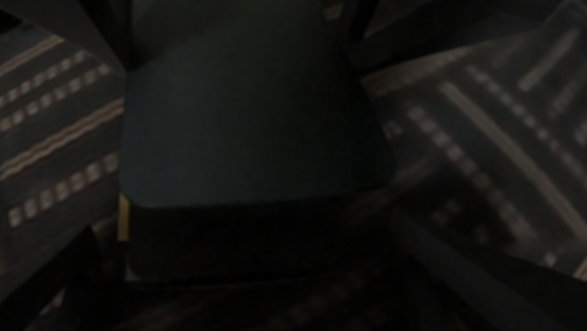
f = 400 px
Question: Determine whether the dark green phone cover located at x=229, y=22 or point x=172, y=89 is closer to the gripper's fingertip.
Answer: Point x=172, y=89

Question: I'm aiming for point x=194, y=91: left or right from here?
Answer: Left

